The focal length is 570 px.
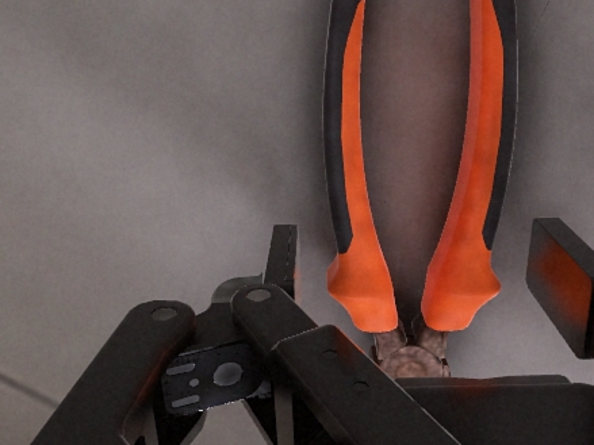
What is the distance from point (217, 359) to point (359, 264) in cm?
6.0

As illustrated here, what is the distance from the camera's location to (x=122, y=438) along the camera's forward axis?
0.083 meters

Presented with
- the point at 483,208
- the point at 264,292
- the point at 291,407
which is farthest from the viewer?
the point at 483,208

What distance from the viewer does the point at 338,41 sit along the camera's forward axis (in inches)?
5.54

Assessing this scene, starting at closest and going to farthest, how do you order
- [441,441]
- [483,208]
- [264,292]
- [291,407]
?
[441,441] < [291,407] < [264,292] < [483,208]

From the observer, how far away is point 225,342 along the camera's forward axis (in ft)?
0.372

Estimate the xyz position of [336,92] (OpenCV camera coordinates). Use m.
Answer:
(0.010, -0.033, 0.145)

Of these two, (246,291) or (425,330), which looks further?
(425,330)

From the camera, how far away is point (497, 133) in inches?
5.78

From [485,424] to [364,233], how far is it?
78mm

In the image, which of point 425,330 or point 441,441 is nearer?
point 441,441

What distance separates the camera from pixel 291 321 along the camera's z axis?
109 mm

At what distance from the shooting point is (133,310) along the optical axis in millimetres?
115

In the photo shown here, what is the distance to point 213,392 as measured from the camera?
0.116m

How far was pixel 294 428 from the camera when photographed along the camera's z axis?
97mm

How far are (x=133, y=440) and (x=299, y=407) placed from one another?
27 mm

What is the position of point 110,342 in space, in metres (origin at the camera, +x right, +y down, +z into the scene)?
(-0.034, 0.022, 0.105)

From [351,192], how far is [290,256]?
0.028 m

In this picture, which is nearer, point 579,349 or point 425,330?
point 579,349

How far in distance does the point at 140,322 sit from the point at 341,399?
0.047 metres

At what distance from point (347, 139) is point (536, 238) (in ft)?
0.192

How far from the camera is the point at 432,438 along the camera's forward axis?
2.93 inches

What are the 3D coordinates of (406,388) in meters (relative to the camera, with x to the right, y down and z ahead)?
(0.018, 0.027, 0.094)
